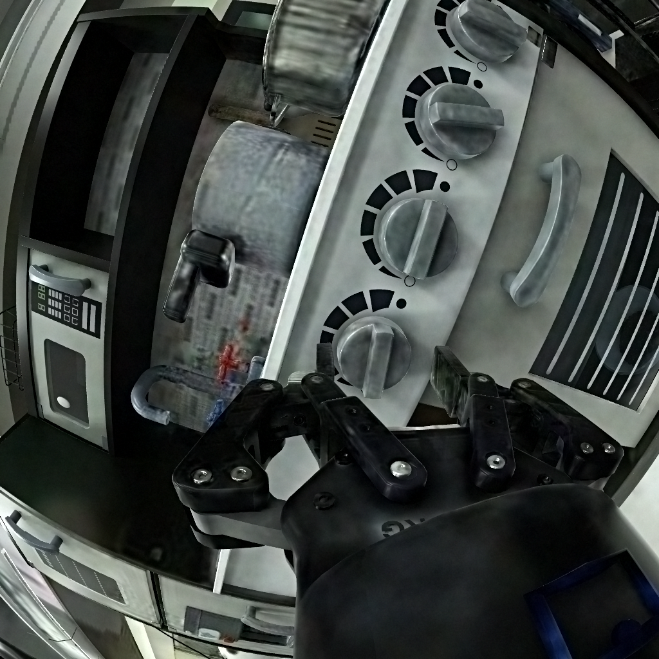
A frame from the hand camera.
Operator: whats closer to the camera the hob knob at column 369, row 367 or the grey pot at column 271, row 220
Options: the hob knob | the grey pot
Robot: the hob knob
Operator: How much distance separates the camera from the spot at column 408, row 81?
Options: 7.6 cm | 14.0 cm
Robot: 14.0 cm
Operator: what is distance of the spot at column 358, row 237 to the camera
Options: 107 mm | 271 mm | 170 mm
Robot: 170 mm
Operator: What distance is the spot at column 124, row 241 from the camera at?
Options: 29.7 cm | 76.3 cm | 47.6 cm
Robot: 29.7 cm
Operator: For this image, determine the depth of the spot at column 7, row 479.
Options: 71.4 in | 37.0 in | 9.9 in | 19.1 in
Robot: 9.9 in
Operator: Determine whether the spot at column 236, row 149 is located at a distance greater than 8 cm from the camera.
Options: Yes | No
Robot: Yes
